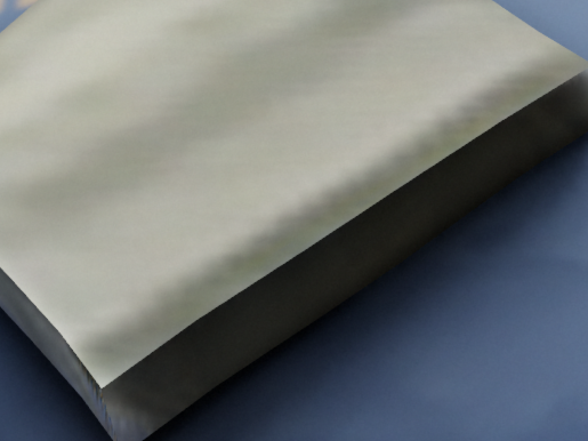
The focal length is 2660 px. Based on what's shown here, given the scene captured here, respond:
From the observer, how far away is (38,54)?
0.28 meters

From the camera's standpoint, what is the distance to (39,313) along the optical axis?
24.4 centimetres

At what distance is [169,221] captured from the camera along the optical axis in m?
0.25

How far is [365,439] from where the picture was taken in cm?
23.4

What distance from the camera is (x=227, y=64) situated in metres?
0.27

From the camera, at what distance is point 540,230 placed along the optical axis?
0.819 feet

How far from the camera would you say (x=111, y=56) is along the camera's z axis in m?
0.28

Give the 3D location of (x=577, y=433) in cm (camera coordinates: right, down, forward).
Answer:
(2.4, 1.8, 22.9)

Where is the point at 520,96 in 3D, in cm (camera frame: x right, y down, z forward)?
(2.2, -1.2, 25.4)

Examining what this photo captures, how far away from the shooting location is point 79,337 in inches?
9.41

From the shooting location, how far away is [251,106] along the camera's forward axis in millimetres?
263
